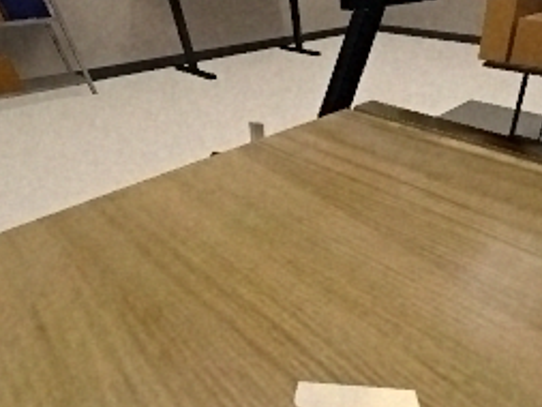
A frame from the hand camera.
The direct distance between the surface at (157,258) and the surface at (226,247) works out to 38 mm.
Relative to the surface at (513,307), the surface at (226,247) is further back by 85 mm.
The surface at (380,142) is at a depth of 329 mm.
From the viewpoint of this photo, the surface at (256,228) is 242 mm away.
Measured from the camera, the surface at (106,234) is 264 mm away.
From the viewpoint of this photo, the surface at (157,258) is 233 mm away.
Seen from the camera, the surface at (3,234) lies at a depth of 283 mm.
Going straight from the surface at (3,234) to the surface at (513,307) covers 307 mm.
